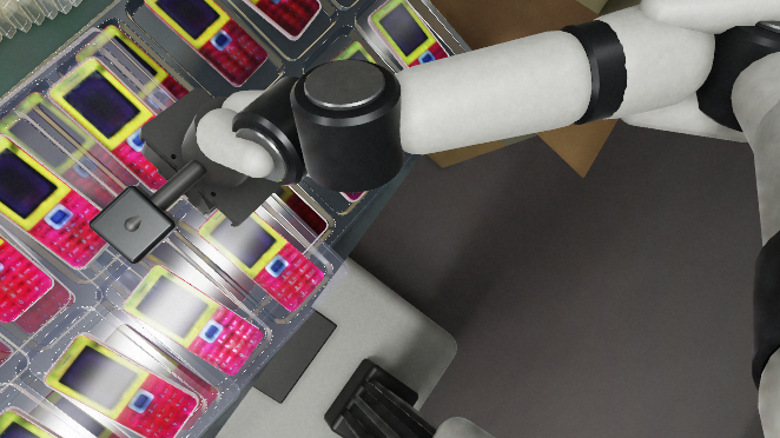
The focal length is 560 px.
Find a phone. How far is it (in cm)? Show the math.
Pixel: (211, 34)
Edges: (189, 45), (222, 10)
Size in the image = sqrt((222 - 189)^2 + (45 - 10)^2) = 48 px
Real size: about 5.2 cm
Depth = focal length * real size / size in the image = 560 * 5.2 / 48 = 60.7 cm
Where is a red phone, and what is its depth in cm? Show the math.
Pixel: (84, 359)
Edges: (60, 355), (183, 425)
Size in the image = sqrt((183 - 60)^2 + (425 - 355)^2) = 142 px
Real size: about 12.4 cm
Depth = focal length * real size / size in the image = 560 * 12.4 / 142 = 48.9 cm
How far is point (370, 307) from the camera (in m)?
1.227
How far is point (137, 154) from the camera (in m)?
0.509
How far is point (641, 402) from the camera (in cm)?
175.4
